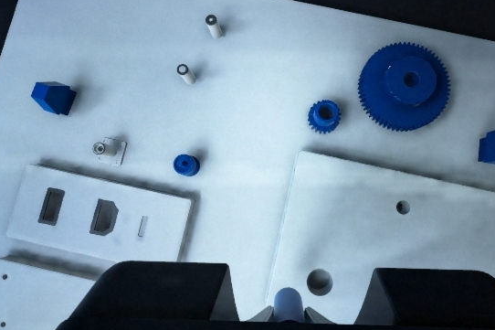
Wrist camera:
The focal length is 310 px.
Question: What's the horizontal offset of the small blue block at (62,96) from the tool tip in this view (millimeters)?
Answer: Left by 156 mm.

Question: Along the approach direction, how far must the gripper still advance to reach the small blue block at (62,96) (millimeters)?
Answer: 101 mm.

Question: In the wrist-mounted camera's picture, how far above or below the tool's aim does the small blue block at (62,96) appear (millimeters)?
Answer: Up by 84 mm.

